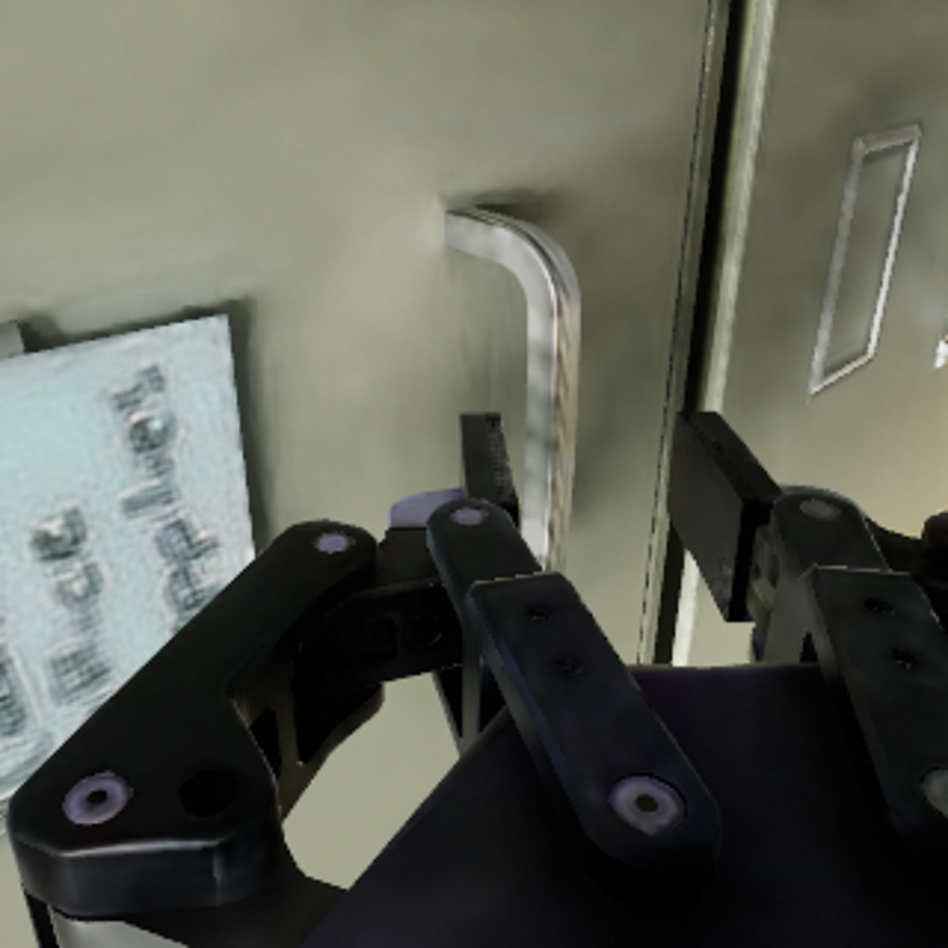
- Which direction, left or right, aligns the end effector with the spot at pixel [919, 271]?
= right
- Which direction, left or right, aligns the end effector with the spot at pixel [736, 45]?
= right
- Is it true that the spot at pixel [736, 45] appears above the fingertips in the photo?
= yes
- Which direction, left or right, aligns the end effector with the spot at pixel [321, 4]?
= left
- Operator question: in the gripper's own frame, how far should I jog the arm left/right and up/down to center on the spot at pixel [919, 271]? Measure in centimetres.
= 17.4 to the right, then 1.5 down
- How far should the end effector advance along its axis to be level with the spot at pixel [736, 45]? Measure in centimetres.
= 11.0
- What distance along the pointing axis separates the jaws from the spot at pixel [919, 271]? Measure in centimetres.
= 21.2
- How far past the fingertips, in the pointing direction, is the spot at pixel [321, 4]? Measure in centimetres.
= 1.6
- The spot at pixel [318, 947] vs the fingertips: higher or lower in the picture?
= lower
